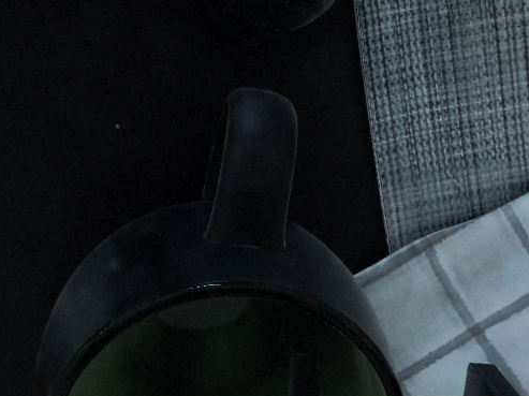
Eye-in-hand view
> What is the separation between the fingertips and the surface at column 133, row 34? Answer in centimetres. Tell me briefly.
That's about 15.1cm.
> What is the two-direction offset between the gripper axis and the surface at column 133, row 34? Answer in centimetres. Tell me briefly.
You'd move 8.3cm left and 10.0cm up.
